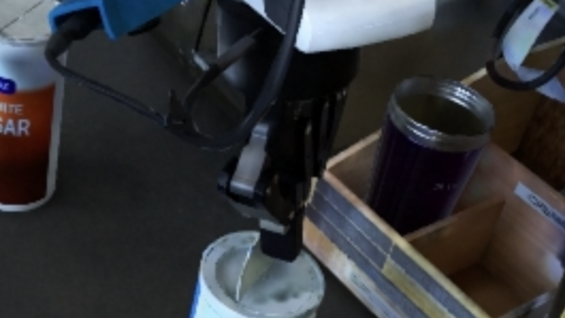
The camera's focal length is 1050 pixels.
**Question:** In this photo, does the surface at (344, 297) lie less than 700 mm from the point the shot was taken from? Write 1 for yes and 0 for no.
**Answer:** 0

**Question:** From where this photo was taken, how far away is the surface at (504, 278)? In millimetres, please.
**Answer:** 951 mm

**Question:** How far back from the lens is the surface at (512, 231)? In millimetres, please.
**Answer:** 928 mm

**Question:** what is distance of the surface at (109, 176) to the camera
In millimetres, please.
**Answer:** 968 mm

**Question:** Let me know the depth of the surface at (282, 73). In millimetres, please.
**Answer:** 384 mm

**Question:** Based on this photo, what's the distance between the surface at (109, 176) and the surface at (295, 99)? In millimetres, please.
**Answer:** 467 mm

